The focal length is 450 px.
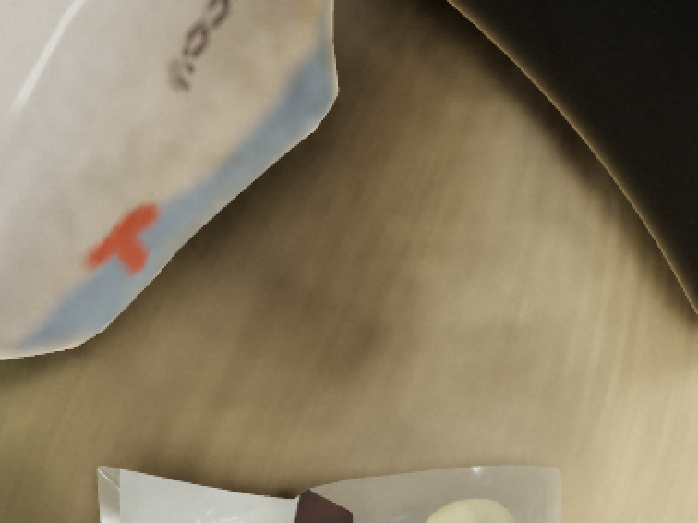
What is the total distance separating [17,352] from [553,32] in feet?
0.38

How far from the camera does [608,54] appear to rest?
7.7 centimetres

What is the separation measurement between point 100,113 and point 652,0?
0.294ft

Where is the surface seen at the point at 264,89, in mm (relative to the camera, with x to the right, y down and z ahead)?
(-12, -26, 65)

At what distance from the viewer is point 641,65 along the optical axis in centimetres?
7.2

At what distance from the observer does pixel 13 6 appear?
0.101 feet

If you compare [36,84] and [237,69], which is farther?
[237,69]

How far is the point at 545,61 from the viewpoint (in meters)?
0.09

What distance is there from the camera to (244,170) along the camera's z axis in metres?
0.07

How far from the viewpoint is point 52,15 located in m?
0.03

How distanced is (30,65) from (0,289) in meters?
0.03

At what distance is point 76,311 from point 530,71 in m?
0.11

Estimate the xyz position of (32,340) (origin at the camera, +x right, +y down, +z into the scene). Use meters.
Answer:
(-0.043, 0.010, 0.050)

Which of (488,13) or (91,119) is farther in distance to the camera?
(488,13)

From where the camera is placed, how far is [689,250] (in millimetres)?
84

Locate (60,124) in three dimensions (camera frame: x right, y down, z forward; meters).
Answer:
(-0.028, -0.015, 0.037)

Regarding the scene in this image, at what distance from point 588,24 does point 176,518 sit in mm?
121

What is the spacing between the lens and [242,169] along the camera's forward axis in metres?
0.07

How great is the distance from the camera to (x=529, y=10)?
0.09 metres

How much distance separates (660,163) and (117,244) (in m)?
0.10

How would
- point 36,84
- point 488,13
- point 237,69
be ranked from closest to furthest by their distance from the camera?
1. point 36,84
2. point 237,69
3. point 488,13

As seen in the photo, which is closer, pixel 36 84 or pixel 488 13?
pixel 36 84

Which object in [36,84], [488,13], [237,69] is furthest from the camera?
[488,13]
